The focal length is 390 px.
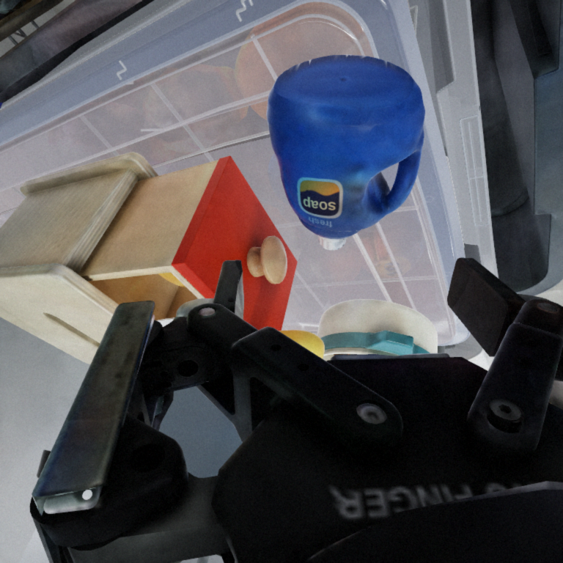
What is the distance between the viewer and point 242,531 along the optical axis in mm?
61

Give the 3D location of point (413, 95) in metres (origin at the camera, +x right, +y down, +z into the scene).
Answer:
(0.057, -0.079, 0.165)

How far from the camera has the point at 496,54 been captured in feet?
1.466

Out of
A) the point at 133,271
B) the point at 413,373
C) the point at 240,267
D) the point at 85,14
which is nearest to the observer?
the point at 413,373

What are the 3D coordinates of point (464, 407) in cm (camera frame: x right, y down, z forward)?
(3.9, 2.6, 8.1)

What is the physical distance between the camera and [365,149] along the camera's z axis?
170 mm

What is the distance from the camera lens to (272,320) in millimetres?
283

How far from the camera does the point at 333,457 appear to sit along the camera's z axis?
0.238 feet

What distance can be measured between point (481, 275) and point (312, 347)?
0.114m

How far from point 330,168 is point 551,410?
13.5 centimetres

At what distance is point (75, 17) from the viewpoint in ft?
0.923

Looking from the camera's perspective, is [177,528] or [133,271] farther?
[133,271]

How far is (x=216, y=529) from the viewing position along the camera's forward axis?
67 mm

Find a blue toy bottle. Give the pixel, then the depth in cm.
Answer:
(327, 113), 16.2 cm

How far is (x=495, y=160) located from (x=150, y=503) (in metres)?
0.586

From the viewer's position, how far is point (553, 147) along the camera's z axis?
0.907 feet

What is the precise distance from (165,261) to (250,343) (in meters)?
0.136

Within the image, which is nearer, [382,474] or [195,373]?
[382,474]
